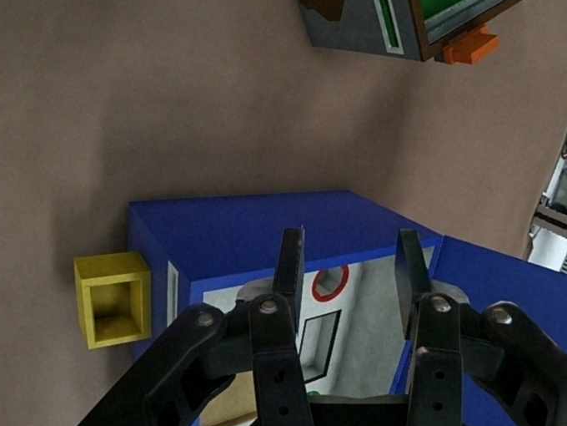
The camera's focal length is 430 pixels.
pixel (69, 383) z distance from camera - 32.8 centimeters
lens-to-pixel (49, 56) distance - 24.1 centimeters
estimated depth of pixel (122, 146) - 29.3 centimeters
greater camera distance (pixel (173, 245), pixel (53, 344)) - pixel (53, 344)
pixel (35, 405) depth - 31.4 centimeters
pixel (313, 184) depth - 40.6 centimeters
